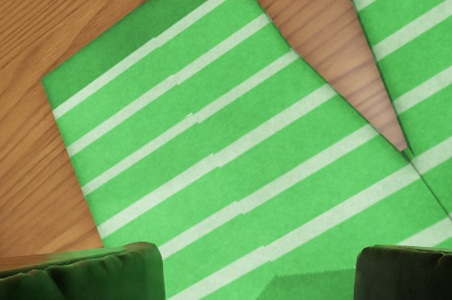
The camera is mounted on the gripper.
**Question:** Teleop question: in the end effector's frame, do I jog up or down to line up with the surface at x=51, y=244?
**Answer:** down

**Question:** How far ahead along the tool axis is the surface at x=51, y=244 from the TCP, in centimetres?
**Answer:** 19.7 cm

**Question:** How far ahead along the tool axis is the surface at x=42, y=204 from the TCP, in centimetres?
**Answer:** 21.0 cm

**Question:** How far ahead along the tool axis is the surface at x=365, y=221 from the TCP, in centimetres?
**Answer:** 13.6 cm

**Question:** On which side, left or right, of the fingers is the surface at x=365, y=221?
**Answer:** right

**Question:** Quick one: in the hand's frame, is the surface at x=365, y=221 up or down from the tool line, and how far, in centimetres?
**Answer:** down by 4.1 cm

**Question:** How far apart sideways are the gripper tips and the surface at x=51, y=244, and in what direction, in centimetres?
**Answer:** left by 9.5 cm

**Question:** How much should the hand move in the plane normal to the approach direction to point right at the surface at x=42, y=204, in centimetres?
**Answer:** left by 10.2 cm, down by 5.8 cm

